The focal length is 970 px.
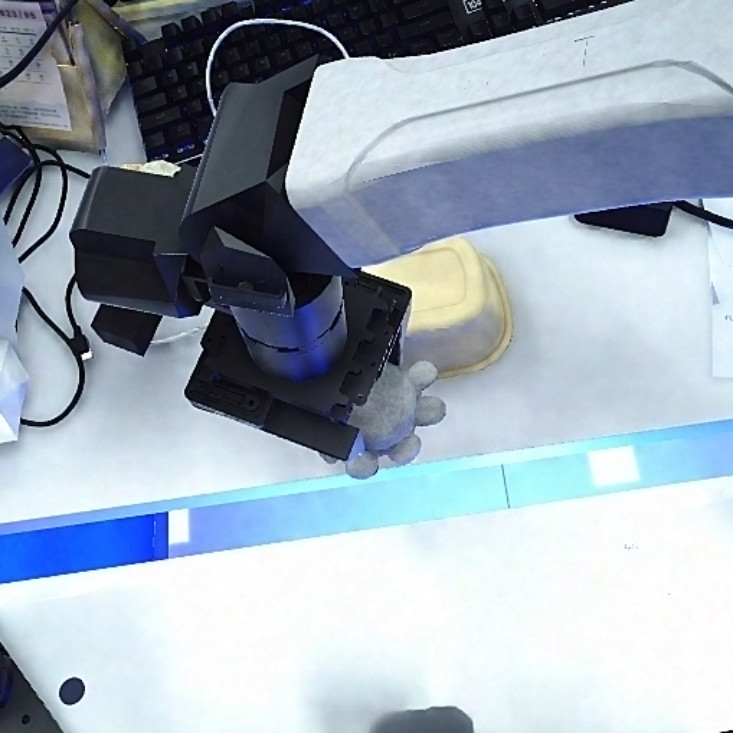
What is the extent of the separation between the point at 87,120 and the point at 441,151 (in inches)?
23.91

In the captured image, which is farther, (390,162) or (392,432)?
(392,432)

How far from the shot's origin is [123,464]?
0.733 m

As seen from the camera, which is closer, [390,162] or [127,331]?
[390,162]

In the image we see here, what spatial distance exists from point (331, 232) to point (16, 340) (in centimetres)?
49.3

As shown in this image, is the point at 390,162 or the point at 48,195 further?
the point at 48,195

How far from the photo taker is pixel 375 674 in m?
0.632

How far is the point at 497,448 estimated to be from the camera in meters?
0.694

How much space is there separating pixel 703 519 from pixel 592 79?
0.427 meters

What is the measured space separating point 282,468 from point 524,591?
7.70 inches

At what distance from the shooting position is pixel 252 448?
0.723m

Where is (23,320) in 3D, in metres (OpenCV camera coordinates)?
(-0.286, -0.038, 0.808)

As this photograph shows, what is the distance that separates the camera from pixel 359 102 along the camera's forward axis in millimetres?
350

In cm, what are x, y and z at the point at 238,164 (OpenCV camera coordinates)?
(-4.9, -7.7, 37.4)

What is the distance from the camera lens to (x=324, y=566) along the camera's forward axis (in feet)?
2.210

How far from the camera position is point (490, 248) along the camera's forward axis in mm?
770

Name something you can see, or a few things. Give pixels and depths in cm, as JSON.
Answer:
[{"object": "black cables", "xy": [77, 343], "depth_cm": 77.5}]

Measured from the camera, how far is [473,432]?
27.64 inches
